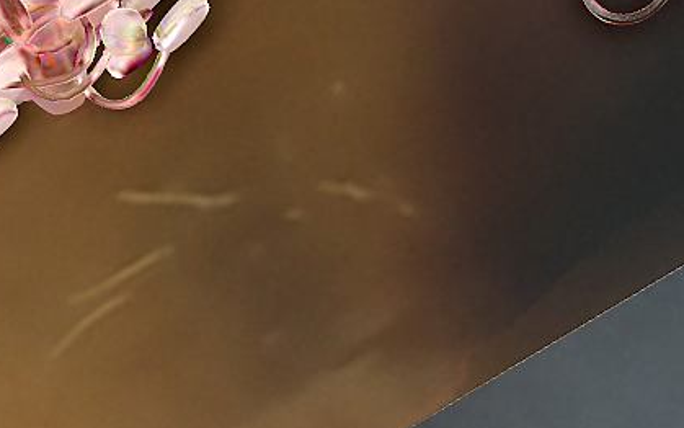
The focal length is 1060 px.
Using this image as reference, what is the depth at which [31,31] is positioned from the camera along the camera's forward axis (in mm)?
269

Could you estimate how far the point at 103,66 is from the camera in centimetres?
27.0

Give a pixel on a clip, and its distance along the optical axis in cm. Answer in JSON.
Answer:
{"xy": [177, 22], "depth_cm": 26.2}

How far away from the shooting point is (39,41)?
27.4cm

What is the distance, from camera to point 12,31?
26.9 centimetres

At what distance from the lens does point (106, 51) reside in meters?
0.270
